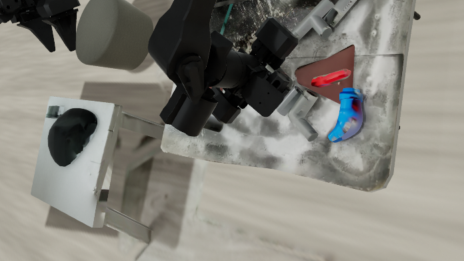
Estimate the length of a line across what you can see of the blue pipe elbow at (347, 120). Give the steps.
Physical size ≈ 8.6 cm
Edges: (342, 140), (356, 88)
Size in pixels = √((356 - 342)² + (140 - 88)²) = 54 px
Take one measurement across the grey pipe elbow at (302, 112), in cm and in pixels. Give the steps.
Physical size ≈ 7.6 cm
Edges: (302, 92), (303, 135)
Size in pixels = √((303 - 302)² + (135 - 92)²) = 43 px
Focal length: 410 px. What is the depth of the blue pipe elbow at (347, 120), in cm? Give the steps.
Depth = focal length × physical size / size in pixels = 410 × 8.6 / 54 = 65.3 cm
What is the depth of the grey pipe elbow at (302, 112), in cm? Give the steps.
Depth = focal length × physical size / size in pixels = 410 × 7.6 / 43 = 72.5 cm
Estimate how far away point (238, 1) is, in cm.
91.1
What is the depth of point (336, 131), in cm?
66.1
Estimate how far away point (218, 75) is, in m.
0.548
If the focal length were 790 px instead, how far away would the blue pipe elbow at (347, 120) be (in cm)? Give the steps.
Depth = focal length × physical size / size in pixels = 790 × 8.6 / 54 = 125.8 cm
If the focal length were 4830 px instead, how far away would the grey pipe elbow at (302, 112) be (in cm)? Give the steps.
Depth = focal length × physical size / size in pixels = 4830 × 7.6 / 43 = 853.7 cm
